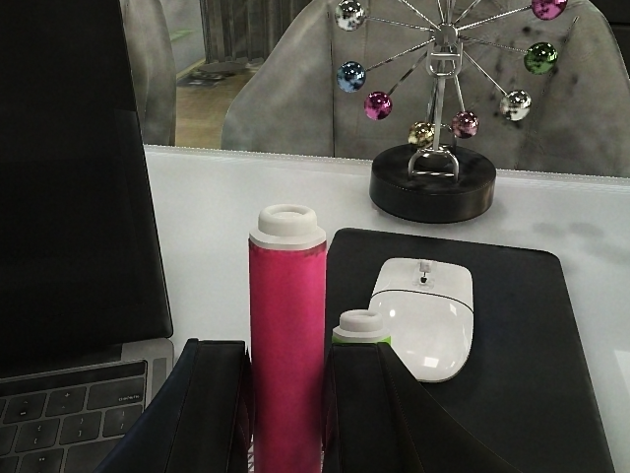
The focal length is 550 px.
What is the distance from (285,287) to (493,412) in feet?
0.661

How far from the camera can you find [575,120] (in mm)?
589

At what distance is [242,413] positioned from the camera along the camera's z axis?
0.100 meters

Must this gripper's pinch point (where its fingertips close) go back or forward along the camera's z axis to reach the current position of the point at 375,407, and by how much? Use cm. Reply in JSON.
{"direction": "back", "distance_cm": 2.3}

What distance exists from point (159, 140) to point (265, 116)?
185 millimetres

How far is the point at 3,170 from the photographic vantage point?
25.7cm

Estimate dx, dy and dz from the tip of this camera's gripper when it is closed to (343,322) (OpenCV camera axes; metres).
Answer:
(0.013, -0.010, 0.017)

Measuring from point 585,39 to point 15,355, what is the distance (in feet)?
1.979

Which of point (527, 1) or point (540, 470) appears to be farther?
point (527, 1)

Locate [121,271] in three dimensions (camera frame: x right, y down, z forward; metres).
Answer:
(-0.100, 0.018, 0.284)

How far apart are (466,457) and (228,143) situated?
0.583 m

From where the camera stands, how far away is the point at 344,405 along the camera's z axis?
0.325 ft

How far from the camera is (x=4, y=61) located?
24.2 centimetres

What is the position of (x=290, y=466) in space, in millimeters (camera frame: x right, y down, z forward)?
(-5, 48, 114)

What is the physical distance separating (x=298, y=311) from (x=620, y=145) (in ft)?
1.729

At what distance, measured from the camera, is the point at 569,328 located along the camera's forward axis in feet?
1.035

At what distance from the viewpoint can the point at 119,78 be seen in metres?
0.254

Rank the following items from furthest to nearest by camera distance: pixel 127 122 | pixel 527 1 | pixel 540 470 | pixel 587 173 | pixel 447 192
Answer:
pixel 527 1
pixel 587 173
pixel 447 192
pixel 127 122
pixel 540 470

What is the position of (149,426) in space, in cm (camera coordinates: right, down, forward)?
(-2.7, 3.1, 9.1)

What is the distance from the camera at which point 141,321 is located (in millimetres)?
295

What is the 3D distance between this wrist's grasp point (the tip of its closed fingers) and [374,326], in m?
0.027

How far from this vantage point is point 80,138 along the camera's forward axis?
0.850ft

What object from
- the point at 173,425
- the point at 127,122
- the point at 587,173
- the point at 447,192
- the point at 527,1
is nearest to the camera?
the point at 173,425

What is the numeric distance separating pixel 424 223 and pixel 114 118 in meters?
0.248

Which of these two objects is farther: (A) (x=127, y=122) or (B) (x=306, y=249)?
(A) (x=127, y=122)

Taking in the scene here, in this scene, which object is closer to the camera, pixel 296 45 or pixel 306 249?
pixel 306 249

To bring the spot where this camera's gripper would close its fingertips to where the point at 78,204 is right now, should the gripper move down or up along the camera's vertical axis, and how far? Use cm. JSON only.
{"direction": "up", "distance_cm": 4.7}
